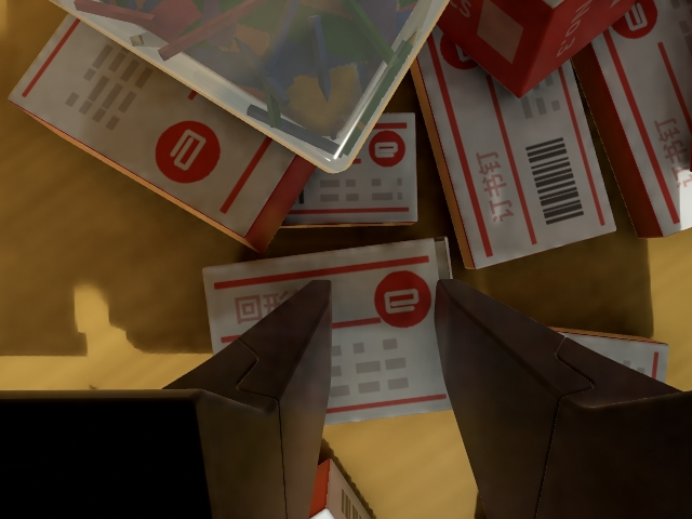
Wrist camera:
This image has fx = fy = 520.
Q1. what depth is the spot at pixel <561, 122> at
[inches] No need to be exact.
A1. 5

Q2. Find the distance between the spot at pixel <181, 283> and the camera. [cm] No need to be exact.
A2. 14

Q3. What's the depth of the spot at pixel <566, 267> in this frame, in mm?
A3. 141

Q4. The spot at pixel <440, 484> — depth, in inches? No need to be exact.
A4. 6

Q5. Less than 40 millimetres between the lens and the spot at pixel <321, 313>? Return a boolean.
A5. false

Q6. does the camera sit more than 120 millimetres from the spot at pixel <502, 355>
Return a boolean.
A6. false

